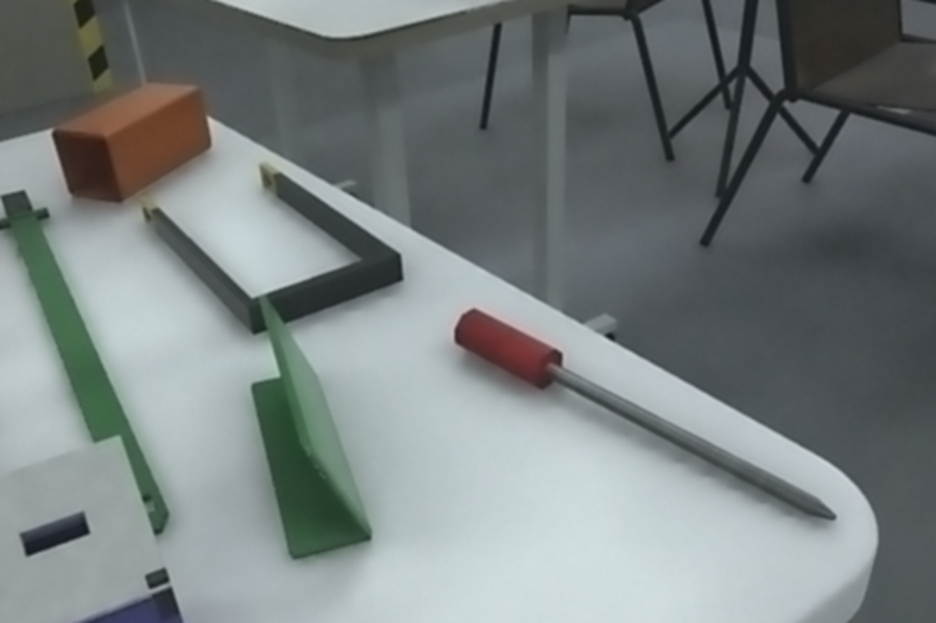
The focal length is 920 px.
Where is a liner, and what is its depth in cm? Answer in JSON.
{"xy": [144, 152], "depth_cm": 53.6}
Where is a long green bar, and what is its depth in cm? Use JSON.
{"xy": [102, 397], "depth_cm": 35.7}
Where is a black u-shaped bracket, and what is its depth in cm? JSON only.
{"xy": [362, 282], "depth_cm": 41.4}
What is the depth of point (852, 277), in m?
1.919
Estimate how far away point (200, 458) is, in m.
0.328
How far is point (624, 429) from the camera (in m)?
0.323
